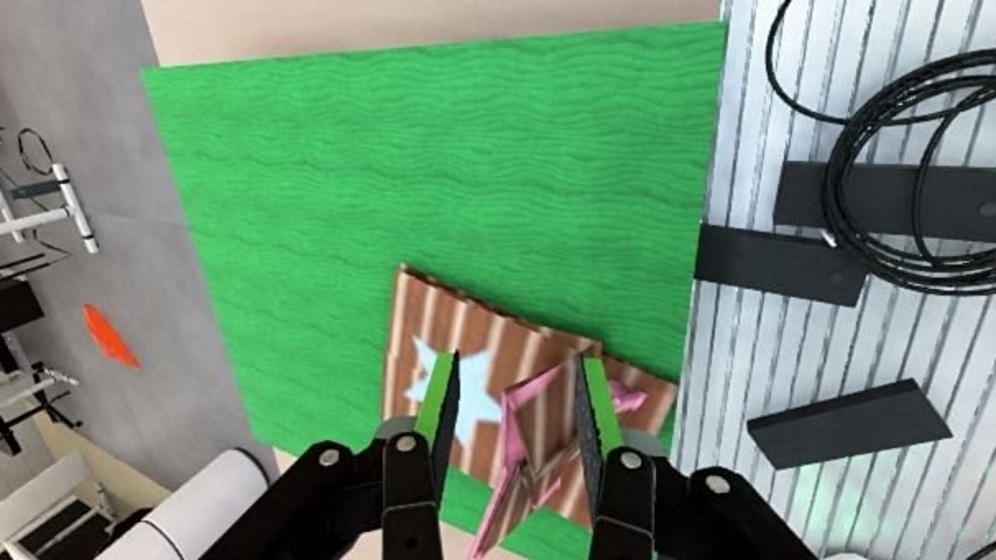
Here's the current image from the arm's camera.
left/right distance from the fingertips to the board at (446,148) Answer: It comes to 5.1 centimetres to the left.
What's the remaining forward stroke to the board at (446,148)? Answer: About 16.6 centimetres.
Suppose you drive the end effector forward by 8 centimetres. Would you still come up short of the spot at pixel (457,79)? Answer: yes
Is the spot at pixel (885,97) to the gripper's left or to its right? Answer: Right!
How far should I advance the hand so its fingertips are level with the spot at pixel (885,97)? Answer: 26.4 centimetres along the approach axis.
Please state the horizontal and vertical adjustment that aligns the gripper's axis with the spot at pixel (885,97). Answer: The in-plane displacement from the gripper axis to the spot at pixel (885,97) amounts to 27.7 centimetres to the right and 8.3 centimetres up.
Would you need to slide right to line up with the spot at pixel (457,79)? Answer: no
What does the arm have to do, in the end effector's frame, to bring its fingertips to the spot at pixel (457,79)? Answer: It's 4.2 centimetres to the left, 9.8 centimetres up and 16.1 centimetres forward in the gripper's frame.
